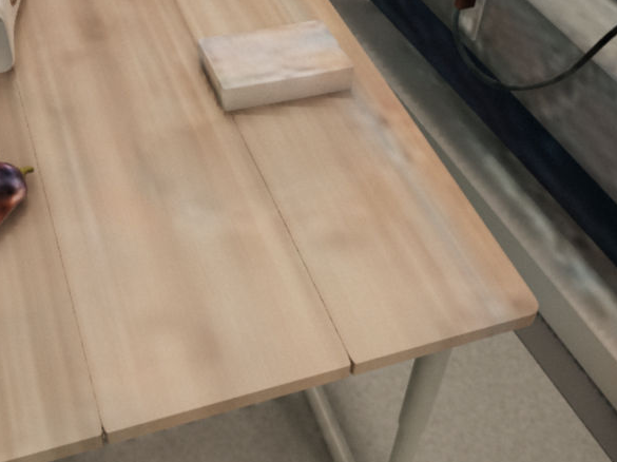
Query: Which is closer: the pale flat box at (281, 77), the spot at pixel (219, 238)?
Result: The spot at pixel (219, 238)
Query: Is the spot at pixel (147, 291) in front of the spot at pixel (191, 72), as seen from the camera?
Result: Yes
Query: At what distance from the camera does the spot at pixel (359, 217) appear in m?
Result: 0.618 meters
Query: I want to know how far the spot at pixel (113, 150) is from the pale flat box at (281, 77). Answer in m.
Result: 0.147 meters
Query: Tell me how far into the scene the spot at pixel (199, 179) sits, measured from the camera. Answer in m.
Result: 0.634 meters
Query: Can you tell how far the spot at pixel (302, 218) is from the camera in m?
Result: 0.613 meters
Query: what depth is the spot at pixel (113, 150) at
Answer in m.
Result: 0.650 meters
